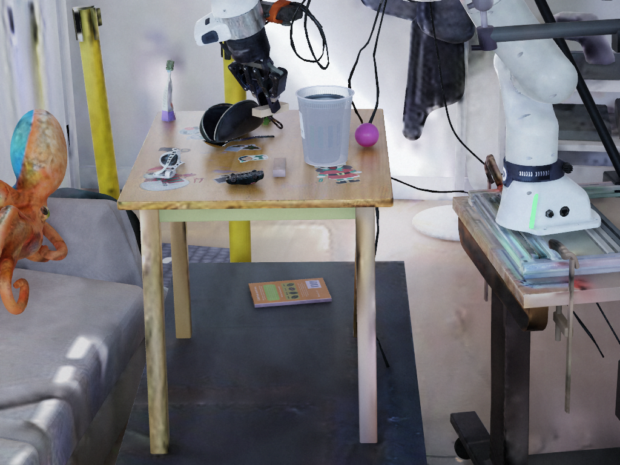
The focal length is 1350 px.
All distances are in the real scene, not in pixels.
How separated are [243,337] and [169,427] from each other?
1.456ft

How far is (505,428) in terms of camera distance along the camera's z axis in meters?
3.05

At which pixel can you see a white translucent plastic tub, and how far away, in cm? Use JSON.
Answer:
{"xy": [315, 125], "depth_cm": 260.5}

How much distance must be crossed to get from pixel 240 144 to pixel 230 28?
418mm

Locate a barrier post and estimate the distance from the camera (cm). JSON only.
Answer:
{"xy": [94, 72], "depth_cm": 406.8}

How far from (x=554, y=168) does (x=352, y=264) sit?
0.86m

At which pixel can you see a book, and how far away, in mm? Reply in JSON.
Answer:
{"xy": [296, 292], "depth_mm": 3392}

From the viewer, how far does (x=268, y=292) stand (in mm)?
3395

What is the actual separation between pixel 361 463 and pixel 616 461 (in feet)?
2.79

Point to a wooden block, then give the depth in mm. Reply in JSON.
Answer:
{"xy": [261, 110], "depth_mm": 2537}

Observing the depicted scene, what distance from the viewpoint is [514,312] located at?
279.9 centimetres

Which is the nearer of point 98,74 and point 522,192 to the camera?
point 522,192

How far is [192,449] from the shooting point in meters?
2.69

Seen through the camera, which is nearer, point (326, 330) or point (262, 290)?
point (326, 330)

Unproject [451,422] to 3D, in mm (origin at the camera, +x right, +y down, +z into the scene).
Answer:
(359, 481, 3424)

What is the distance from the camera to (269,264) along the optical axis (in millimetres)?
3592

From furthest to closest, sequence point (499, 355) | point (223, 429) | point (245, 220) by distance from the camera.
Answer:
point (499, 355) → point (223, 429) → point (245, 220)

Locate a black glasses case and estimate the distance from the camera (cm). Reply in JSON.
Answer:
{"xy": [218, 122], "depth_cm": 274.6}

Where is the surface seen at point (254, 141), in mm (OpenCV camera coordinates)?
(-115, -190, 2814)

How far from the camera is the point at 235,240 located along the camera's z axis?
12.894ft

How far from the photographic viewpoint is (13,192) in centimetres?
346.0

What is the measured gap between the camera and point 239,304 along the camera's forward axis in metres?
3.35
